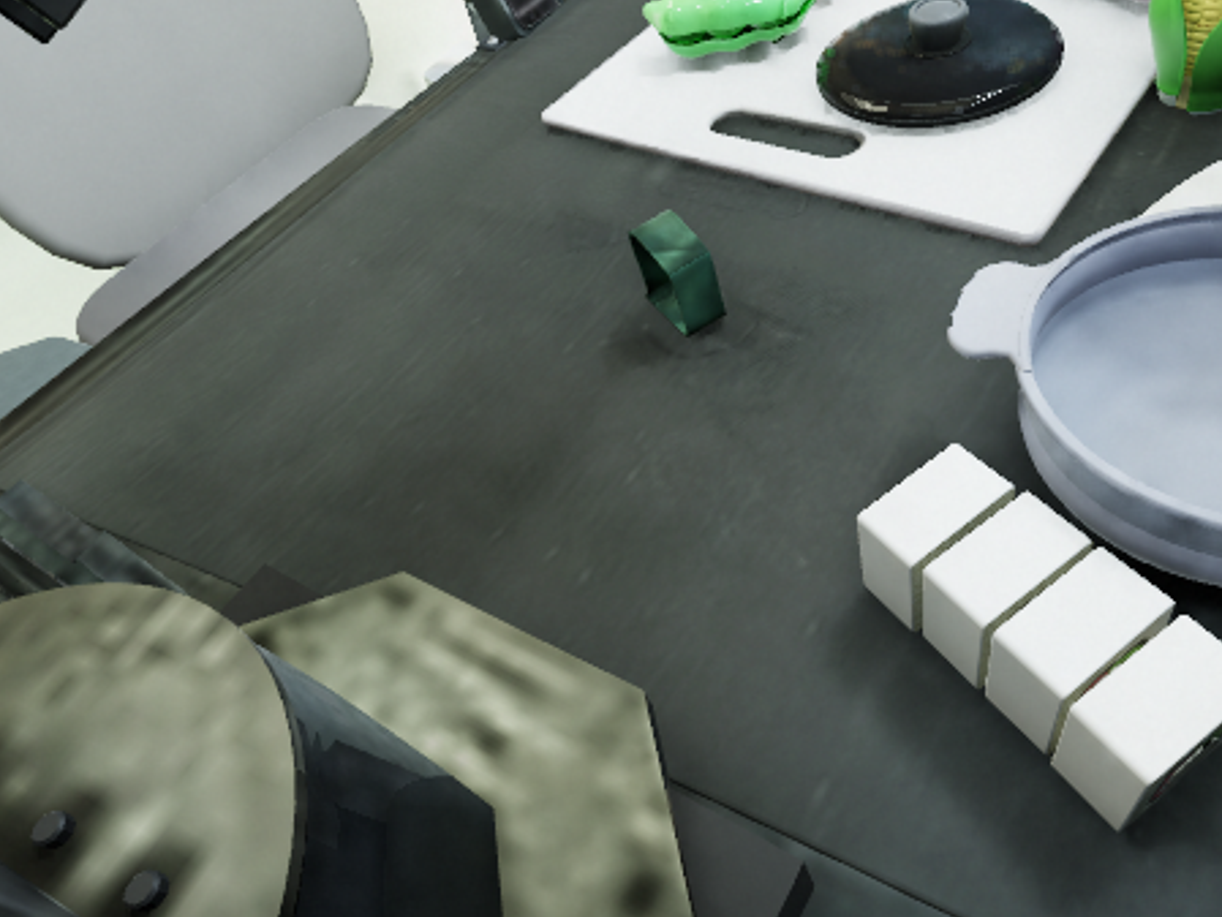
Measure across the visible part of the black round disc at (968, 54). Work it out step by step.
True span ≈ 11.4 cm
Edges: (816, 85), (1061, 36)
Span in pixels = sqrt((1061 - 816)^2 + (85 - 36)^2) = 250 px
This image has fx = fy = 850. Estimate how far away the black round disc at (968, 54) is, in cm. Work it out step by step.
Distance from the camera = focal length * true span / span in pixels = 850 * 11.4 / 250 = 38.8 cm
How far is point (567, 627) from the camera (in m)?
0.27
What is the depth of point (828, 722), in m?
0.23
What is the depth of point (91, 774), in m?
0.13
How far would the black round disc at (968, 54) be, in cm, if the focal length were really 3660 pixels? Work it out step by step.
Distance from the camera = focal length * true span / span in pixels = 3660 * 11.4 / 250 = 166.9 cm
